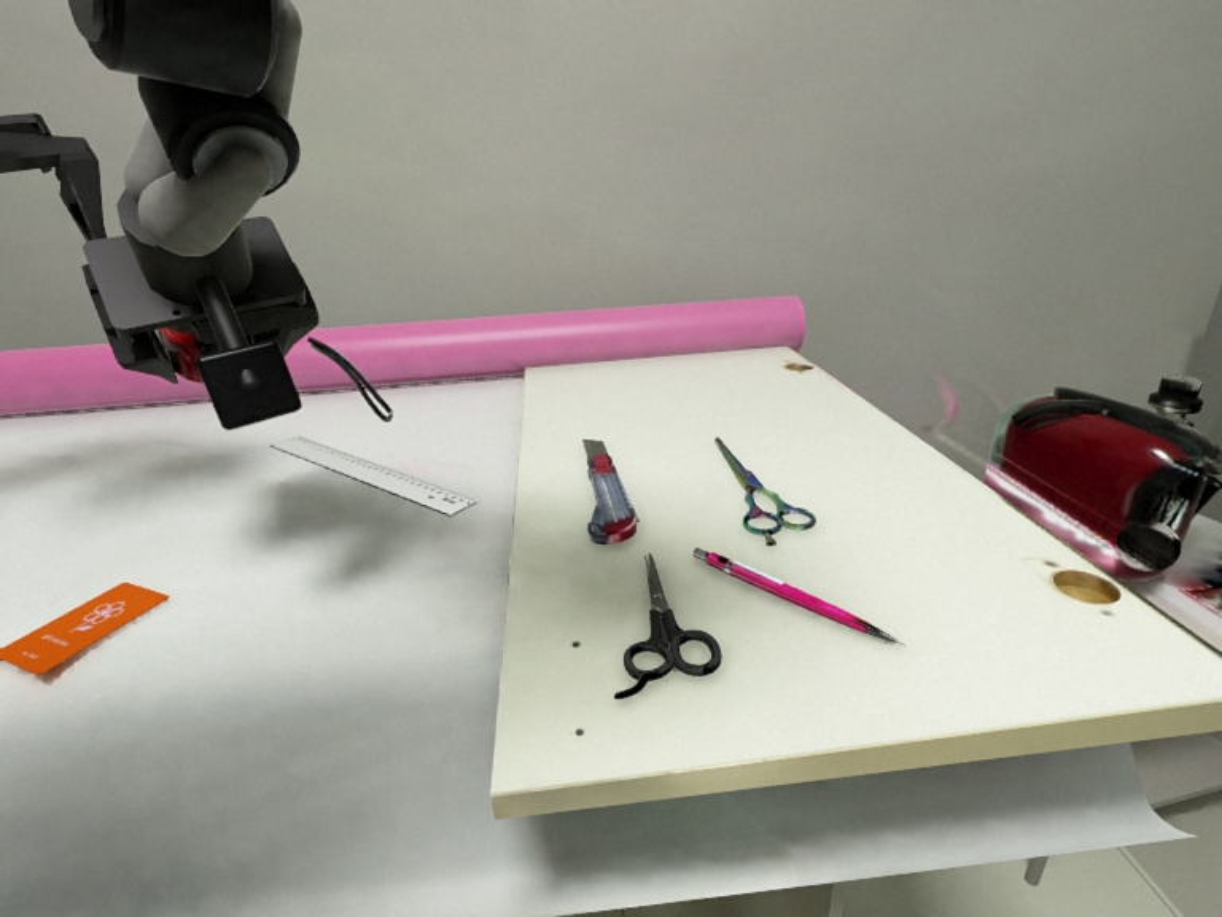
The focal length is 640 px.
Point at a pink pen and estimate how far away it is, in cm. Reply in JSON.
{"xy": [786, 589], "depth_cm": 40.0}
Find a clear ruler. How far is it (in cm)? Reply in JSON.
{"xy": [361, 473], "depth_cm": 65.0}
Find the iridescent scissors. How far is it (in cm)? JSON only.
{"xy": [751, 483], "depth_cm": 54.1}
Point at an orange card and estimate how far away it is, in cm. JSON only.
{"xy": [64, 640], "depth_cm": 42.9}
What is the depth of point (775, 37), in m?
1.062
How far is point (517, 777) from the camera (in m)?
0.298
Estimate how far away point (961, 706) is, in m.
0.320
